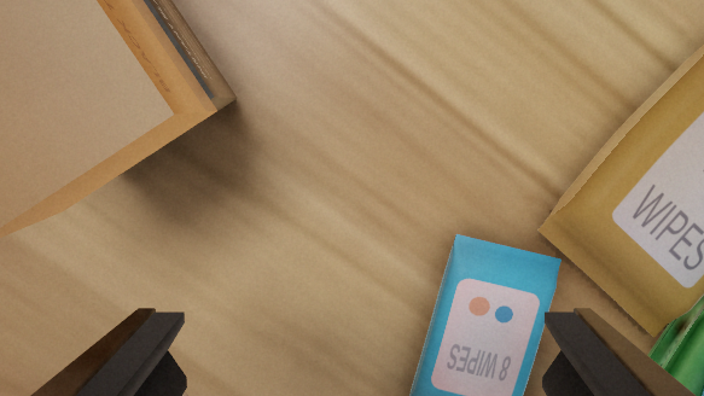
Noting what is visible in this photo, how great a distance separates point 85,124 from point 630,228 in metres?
0.242

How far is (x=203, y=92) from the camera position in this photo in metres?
0.258

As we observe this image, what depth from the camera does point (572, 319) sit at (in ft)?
0.560

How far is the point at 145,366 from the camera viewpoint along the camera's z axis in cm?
14.8

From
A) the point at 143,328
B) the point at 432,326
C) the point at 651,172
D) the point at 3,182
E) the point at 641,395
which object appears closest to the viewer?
the point at 641,395

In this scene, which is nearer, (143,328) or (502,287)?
(143,328)

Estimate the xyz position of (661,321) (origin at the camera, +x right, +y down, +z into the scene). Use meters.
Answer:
(0.152, 0.061, 0.342)

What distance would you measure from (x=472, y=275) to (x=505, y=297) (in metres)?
0.019

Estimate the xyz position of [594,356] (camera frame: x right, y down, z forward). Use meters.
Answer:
(0.051, 0.033, 0.147)

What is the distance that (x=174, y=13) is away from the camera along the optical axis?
12.01 inches

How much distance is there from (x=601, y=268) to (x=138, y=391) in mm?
246

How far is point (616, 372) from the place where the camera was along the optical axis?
5.49 inches

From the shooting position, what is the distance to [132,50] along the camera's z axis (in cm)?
18.6

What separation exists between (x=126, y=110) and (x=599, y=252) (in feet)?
0.767

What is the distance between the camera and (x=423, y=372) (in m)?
0.339

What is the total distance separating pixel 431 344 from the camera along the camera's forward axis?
1.106 feet

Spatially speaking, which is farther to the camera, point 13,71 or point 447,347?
point 447,347
